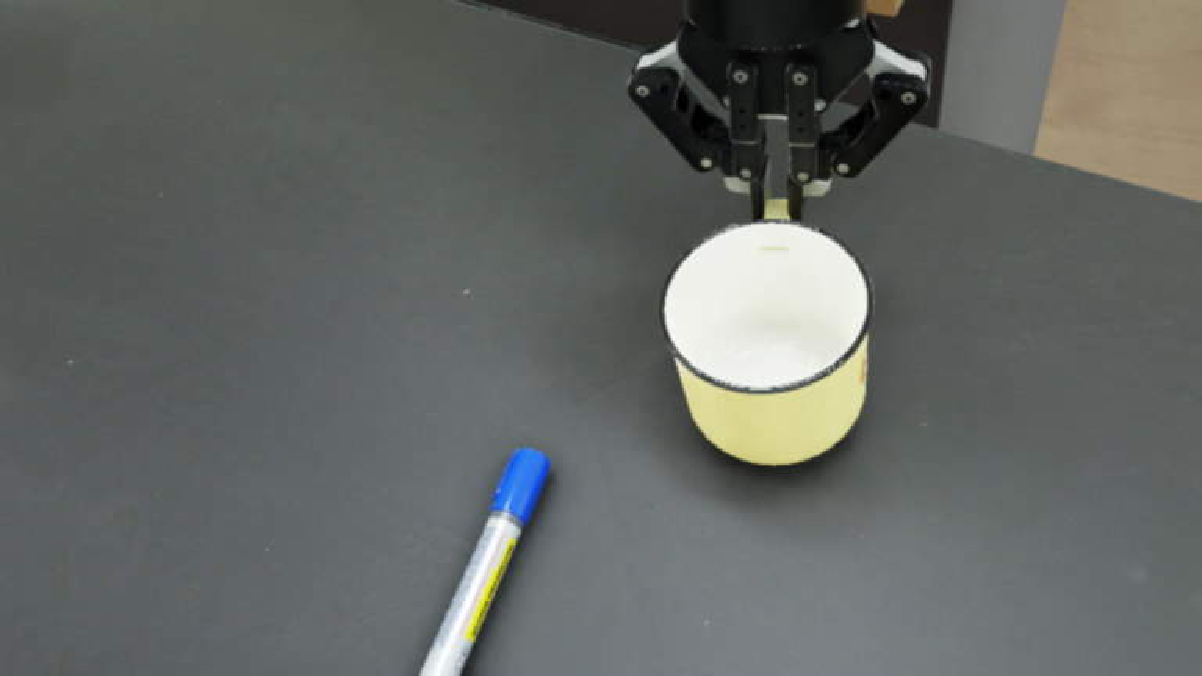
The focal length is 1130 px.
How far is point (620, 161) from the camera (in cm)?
68.7
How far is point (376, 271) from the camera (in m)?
0.67
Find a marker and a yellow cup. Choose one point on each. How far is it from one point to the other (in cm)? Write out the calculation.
Marker: at (490, 559), depth ≈ 53.6 cm
Yellow cup: at (800, 371), depth ≈ 57.6 cm
Difference in the image plane ≈ 17.7 cm
Depth difference = 57.6 − 53.6 = 4.0 cm
Straight-line distance = √(difference in the image plane² + depth difference²) = √(17.7² + 4.0²) = 18.1 cm
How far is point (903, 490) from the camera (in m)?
0.54
